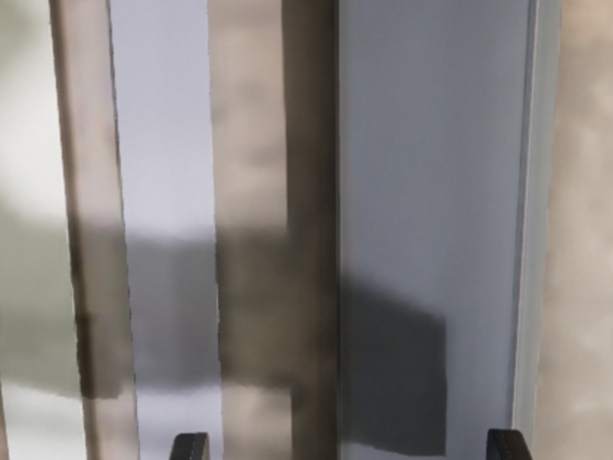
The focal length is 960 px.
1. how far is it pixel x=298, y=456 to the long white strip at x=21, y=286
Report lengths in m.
0.075m.
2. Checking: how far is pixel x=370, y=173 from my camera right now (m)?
0.186m.
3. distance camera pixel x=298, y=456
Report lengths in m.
0.226m.
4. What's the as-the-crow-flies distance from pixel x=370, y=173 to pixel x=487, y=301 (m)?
0.036m.
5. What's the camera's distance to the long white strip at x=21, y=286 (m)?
0.215m.
